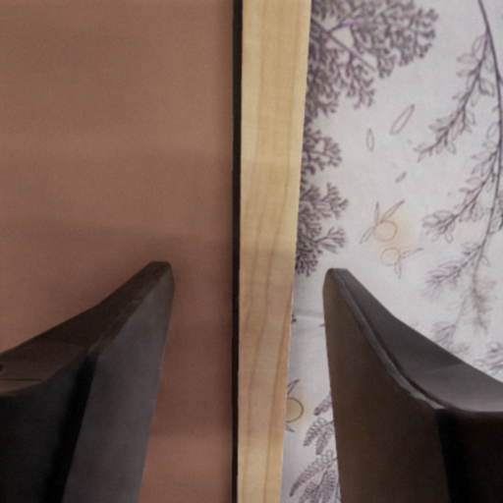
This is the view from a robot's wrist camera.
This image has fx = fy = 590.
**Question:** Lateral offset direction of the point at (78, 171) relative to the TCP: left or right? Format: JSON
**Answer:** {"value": "left"}

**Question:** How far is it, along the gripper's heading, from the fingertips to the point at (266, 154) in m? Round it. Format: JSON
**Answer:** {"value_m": 0.02}

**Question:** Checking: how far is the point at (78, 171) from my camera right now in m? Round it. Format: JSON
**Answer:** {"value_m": 0.16}

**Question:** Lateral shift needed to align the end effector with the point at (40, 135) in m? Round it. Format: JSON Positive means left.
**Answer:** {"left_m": 0.05}

